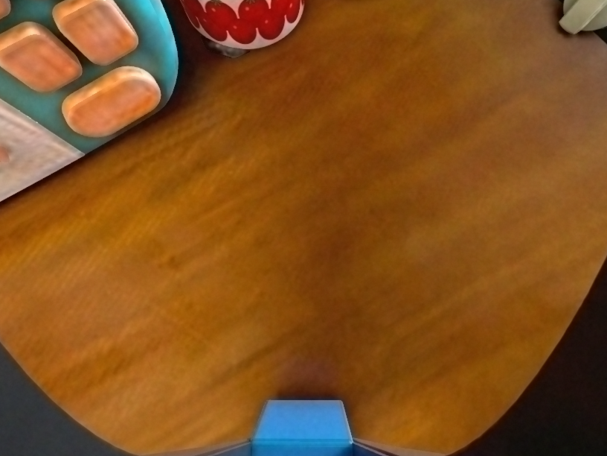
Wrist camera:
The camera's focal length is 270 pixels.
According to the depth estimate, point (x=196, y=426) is 10.6 centimeters from the camera.
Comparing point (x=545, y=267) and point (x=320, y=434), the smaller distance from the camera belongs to point (x=320, y=434).
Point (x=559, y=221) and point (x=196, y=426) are 17.9 centimeters apart.
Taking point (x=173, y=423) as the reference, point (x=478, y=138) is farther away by 2.4 centimeters.
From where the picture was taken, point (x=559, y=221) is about 12.0 centimeters away.
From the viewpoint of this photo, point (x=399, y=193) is 12.6 centimeters away.
